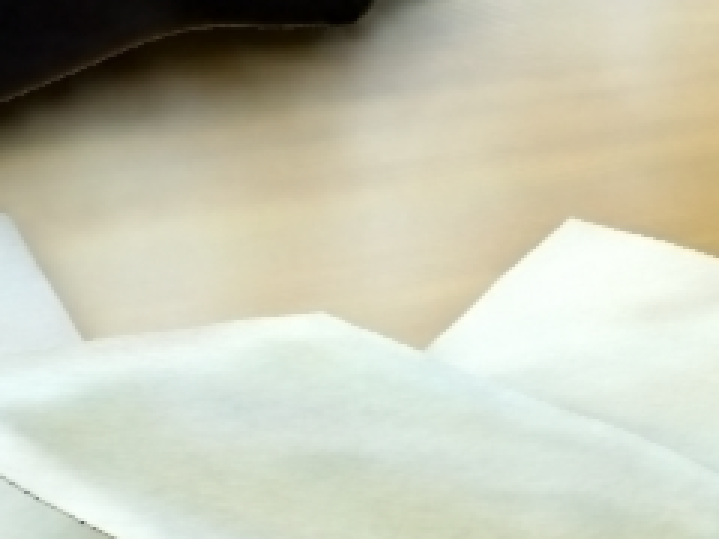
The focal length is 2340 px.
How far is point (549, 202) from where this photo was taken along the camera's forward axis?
0.523 meters

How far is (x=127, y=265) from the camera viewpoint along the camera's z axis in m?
0.503

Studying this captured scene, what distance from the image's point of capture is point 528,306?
1.528ft

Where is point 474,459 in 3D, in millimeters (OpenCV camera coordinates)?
(19, 32, 389)

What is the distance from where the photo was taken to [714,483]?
0.398 m

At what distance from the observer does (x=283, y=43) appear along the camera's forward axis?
60.1cm

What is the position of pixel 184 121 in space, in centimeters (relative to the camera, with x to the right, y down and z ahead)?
(-4.2, -3.5, 56.3)

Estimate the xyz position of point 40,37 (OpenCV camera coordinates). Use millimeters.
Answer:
(-75, -55, 562)

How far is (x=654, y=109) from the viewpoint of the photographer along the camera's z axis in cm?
56.3

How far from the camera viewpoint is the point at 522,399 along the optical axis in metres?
0.412

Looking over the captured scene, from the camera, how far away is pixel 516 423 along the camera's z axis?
40.4cm

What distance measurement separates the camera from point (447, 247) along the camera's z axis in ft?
1.661
